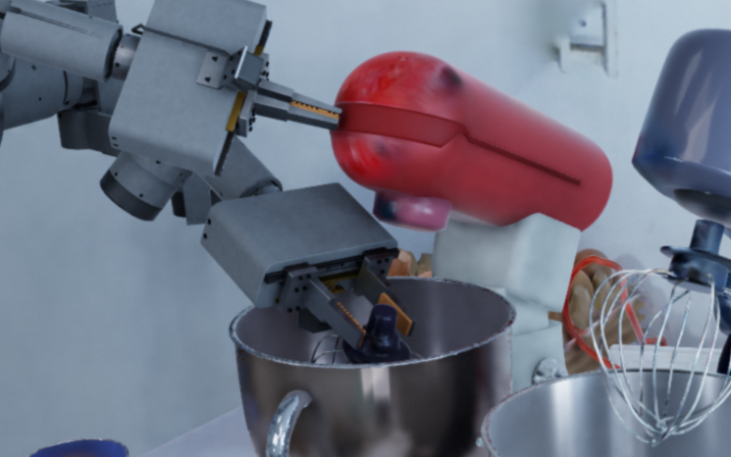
- distance camera the red cord at pixel (572, 330)
- ~1.66m
- From where this photo was taken, how far away is the spot at pixel (392, 316)?
- ~1.29m
- What is the true 3D distance from the red cord at pixel (572, 330) to the spot at pixel (291, 430)?
- ~0.53m
- What's the spatial distance between the spot at pixel (298, 266) and the spot at pixel (232, 19)?
- ~0.20m
